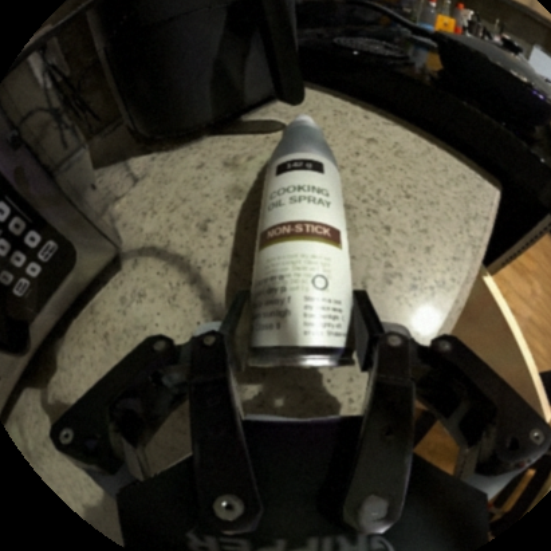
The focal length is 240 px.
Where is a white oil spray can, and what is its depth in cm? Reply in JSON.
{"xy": [290, 292], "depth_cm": 9.7}
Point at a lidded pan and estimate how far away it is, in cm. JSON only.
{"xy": [468, 43], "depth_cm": 17.5}
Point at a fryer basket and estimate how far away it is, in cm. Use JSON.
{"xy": [164, 59], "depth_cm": 15.1}
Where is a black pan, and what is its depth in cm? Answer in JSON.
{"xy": [485, 73], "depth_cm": 18.0}
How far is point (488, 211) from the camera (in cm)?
19.9
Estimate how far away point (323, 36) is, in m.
0.384
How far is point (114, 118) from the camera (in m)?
0.316
